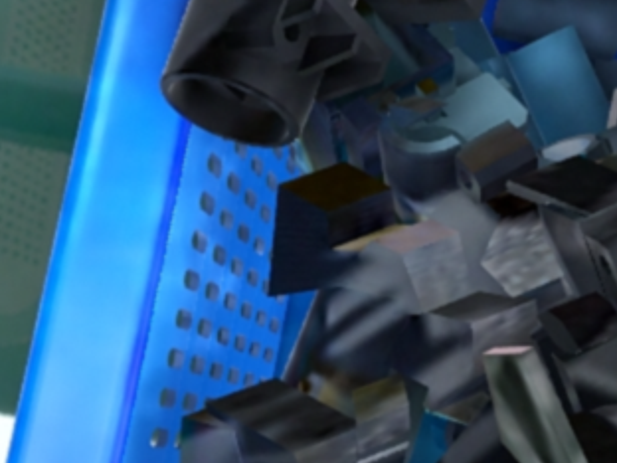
What depth would a depth sensor at the camera report for pixel x=467, y=50 (cm)?
roughly 29.2cm

What is the depth value of the black plastic moulding seen at x=252, y=64 (cm)?
roughly 20.0cm

What's the distance to pixel x=388, y=327 from the camera position (cm)?
roughly 21.8cm

How much distance separates the camera from pixel x=109, y=194 (cm)?
roughly 21.7cm

